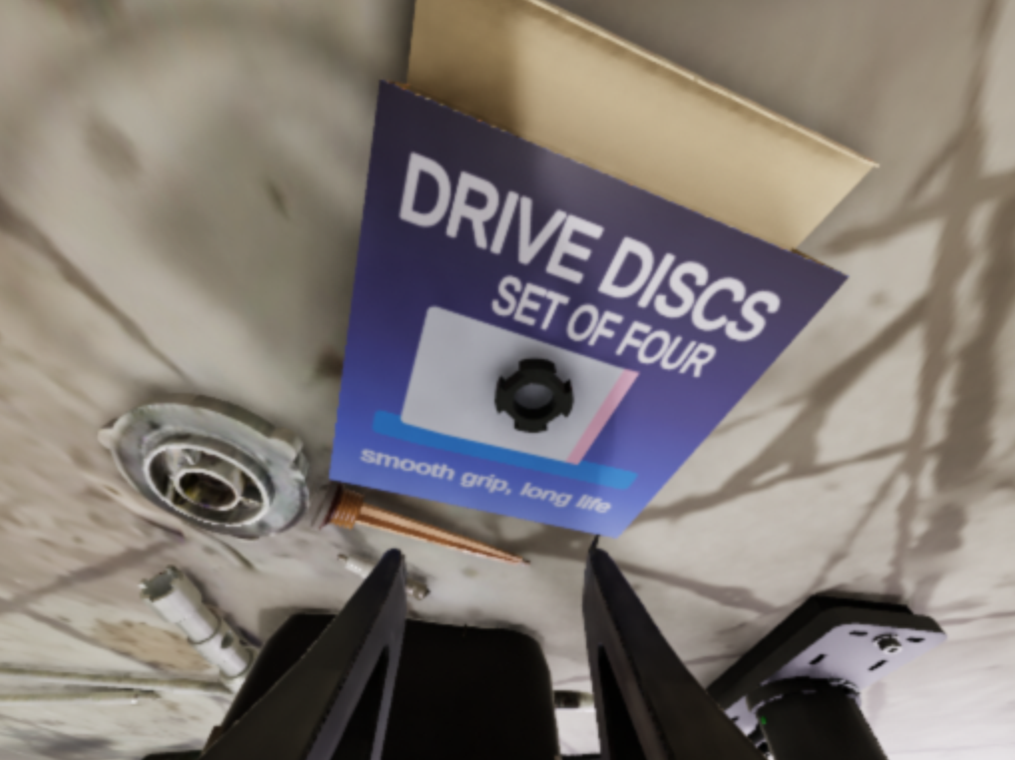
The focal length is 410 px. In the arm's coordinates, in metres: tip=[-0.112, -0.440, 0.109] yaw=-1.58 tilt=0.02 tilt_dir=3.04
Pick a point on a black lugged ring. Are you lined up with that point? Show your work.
Black lugged ring: at (505, 395)
Where the gripper would land: (502, 424)
Error right in the image ~ 0.001 m
Error up in the image ~ 0.016 m
Image right, in the arm's axes = (cos(yaw), sin(yaw)) = (cos(-1.58), sin(-1.58)) = (-0.009, -1.000)
Image up, in the arm's axes = (-sin(yaw), cos(yaw)) = (1.000, -0.009)
Move = error right * image right + error up * image up = 0.001 * (-0.009, -1.000) + 0.016 * (1.000, -0.009) = (0.016, -0.001) m
Goal = tip + move = (-0.112, -0.440) + (0.016, -0.001) = (-0.096, -0.441) m
Distance to move = sqrt(0.016**2 + (-0.001)**2) = 0.016 m
Lined up (within 0.02 m)? 0.016 < 0.02, so yes
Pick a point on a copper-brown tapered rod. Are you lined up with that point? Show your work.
Copper-brown tapered rod: at (330, 509)
Where the gripper would land: (502, 424)
Error right in the image ~ -0.076 m
Error up in the image ~ -0.056 m
Image right, in the arm's axes = (cos(yaw), sin(yaw)) = (cos(-1.58), sin(-1.58)) = (-0.009, -1.000)
Image up, in the arm's axes = (-sin(yaw), cos(yaw)) = (1.000, -0.009)
Move = error right * image right + error up * image up = -0.076 * (-0.009, -1.000) + (-0.056) * (1.000, -0.009) = (-0.055, 0.077) m
Goal = tip + move = (-0.112, -0.440) + (-0.055, 0.077) = (-0.167, -0.363) m
Distance to move = sqrt((-0.055)**2 + 0.077**2) = 0.095 m
Lined up (within 0.02 m)? 0.095 >= 0.02, so no
